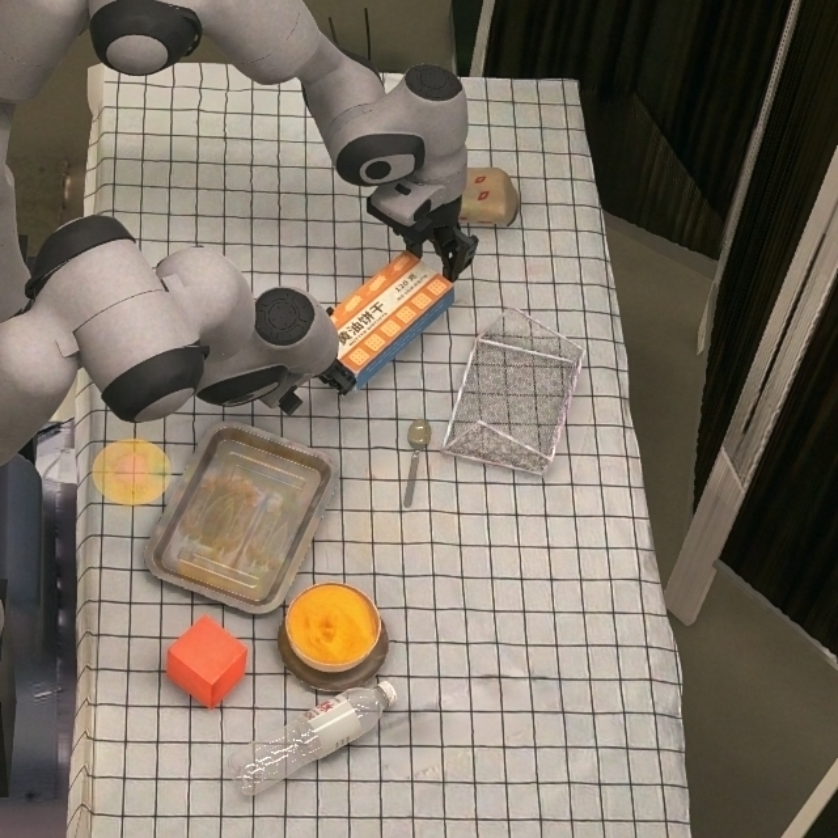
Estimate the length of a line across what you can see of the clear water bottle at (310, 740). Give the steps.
True span ≈ 5.4 cm
Endpoints: (298, 717), (320, 758)
Apparent span = √((320 − 298)² + (758 − 717)²) = 47 px
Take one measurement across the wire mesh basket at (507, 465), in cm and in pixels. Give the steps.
True span ≈ 14.8 cm
Endpoints: (463, 375), (568, 408)
Apparent span = √((568 − 463)² + (408 − 375)²) = 110 px
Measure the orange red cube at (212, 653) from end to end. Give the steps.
True span ≈ 8.9 cm
Endpoints: (184, 689), (229, 633)
Apparent span = √((229 − 184)² + (689 − 633)²) = 72 px
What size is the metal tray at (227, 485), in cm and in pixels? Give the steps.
True span ≈ 18.5 cm
Endpoints: (176, 486), (308, 546)
Apparent span = √((308 − 176)² + (546 − 486)²) = 145 px
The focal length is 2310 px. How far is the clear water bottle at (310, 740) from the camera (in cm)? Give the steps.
Distance = focal length × true span ÷ apparent span = 2310 × 5.4 ÷ 47 = 265.4 cm
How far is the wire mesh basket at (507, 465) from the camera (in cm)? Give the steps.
Distance = focal length × true span ÷ apparent span = 2310 × 14.8 ÷ 110 = 310.8 cm
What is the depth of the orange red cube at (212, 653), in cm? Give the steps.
Distance = focal length × true span ÷ apparent span = 2310 × 8.9 ÷ 72 = 285.5 cm
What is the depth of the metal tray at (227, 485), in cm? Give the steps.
Distance = focal length × true span ÷ apparent span = 2310 × 18.5 ÷ 145 = 294.7 cm
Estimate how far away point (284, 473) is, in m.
2.966
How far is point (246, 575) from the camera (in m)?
2.876
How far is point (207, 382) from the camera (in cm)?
267.9
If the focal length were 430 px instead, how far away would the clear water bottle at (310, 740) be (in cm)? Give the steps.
Distance = focal length × true span ÷ apparent span = 430 × 5.4 ÷ 47 = 49.4 cm
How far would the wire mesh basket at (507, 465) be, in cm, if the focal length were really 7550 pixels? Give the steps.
Distance = focal length × true span ÷ apparent span = 7550 × 14.8 ÷ 110 = 1015.8 cm
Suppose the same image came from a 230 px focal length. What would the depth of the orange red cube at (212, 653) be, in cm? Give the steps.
Distance = focal length × true span ÷ apparent span = 230 × 8.9 ÷ 72 = 28.4 cm
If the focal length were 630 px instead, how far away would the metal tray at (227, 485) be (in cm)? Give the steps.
Distance = focal length × true span ÷ apparent span = 630 × 18.5 ÷ 145 = 80.4 cm
